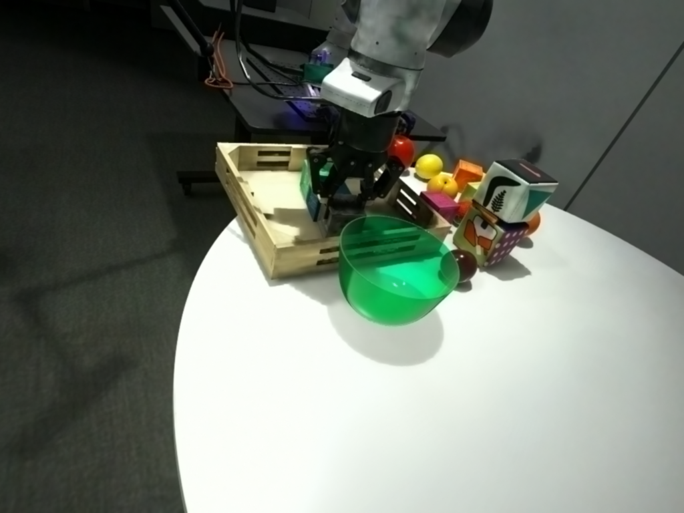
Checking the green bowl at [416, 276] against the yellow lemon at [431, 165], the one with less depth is the green bowl.
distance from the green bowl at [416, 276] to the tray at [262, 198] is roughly twenty-eight centimetres
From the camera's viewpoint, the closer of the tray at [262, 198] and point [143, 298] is the tray at [262, 198].
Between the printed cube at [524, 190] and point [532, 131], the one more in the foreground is the printed cube at [524, 190].
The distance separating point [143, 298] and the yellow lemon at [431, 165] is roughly one hundred seven centimetres.
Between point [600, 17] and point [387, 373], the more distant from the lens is point [600, 17].
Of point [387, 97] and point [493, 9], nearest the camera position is point [387, 97].
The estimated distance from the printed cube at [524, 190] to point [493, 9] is one hundred fifty-two centimetres.
